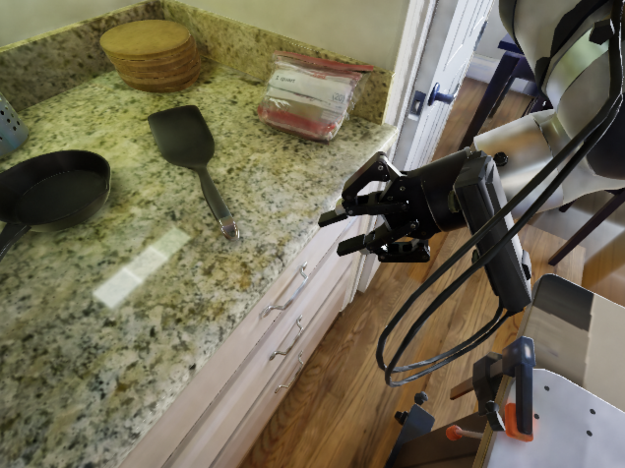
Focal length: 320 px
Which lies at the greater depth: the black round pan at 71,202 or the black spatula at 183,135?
black spatula
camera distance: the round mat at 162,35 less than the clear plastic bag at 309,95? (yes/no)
No.
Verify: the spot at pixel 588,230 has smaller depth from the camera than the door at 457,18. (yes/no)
No.
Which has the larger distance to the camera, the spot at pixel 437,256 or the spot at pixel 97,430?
spot at pixel 437,256
